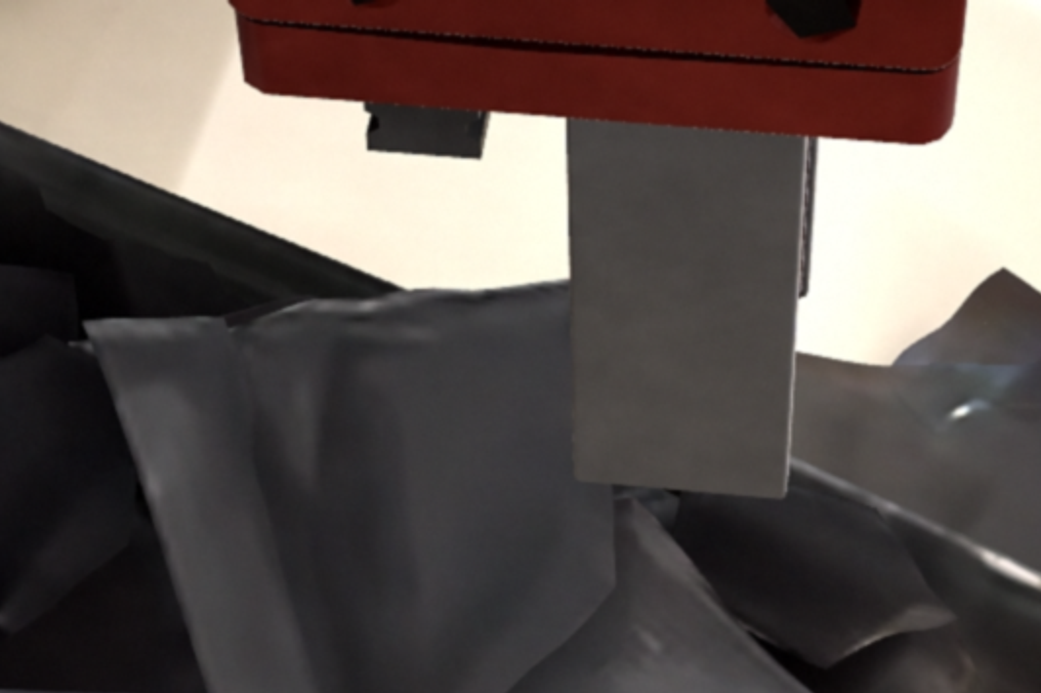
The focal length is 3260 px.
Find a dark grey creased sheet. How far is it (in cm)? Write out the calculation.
Location: (385, 514)
Endpoints: (175, 595), (612, 507)
Span in the image = √((612 − 175)² + (595 − 507)²) = 446 px
Actual span ≈ 5.4 cm
Distance from the camera = focal length × actual span / span in the image = 3260 × 5.4 / 446 = 39.5 cm
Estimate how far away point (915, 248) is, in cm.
53.9
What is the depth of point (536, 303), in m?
0.387
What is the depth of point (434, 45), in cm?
18.9
